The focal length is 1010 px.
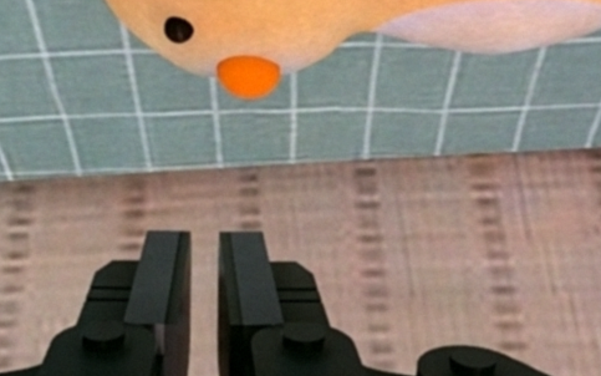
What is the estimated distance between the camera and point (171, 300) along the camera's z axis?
130 mm

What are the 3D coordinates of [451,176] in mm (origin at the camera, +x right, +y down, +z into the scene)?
(82, -7, 561)

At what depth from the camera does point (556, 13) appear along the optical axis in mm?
314

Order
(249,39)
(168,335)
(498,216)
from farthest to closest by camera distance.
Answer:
(498,216)
(249,39)
(168,335)

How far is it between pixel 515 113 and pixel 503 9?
206mm

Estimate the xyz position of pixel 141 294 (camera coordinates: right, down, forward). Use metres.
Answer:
(-0.021, 0.014, 0.131)

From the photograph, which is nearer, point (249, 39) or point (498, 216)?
point (249, 39)

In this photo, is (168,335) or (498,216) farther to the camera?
(498,216)

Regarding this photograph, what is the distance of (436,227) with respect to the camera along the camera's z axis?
0.545m

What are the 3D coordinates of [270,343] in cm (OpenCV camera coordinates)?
(-0.3, 1.8, 11.7)

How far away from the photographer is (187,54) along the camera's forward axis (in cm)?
33.2

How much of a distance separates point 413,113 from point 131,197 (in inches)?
6.53

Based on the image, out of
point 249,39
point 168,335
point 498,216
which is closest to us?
point 168,335

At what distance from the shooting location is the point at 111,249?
54.4cm

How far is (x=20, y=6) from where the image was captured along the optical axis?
43.0 centimetres

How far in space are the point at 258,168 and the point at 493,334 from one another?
0.157m

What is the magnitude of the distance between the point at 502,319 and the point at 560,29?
224mm

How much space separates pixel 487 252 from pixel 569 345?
0.062 m

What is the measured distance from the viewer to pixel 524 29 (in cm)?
32.0

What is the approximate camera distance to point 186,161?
1.751 feet

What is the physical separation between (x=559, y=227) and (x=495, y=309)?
6.0 centimetres

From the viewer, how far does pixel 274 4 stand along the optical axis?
309mm

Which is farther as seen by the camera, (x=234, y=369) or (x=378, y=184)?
(x=378, y=184)
